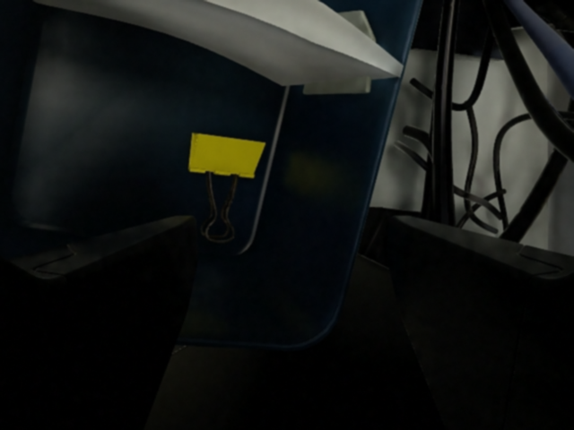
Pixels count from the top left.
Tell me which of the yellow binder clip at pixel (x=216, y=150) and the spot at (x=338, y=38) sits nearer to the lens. the spot at (x=338, y=38)
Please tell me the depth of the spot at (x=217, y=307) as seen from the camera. 7.2 inches
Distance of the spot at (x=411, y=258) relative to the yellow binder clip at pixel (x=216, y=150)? 6.3 inches
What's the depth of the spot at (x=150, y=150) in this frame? 9.1 inches
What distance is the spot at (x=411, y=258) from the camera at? 3.5 inches
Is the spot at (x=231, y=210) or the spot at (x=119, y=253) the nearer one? the spot at (x=119, y=253)
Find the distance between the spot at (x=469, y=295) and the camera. 2.6 inches
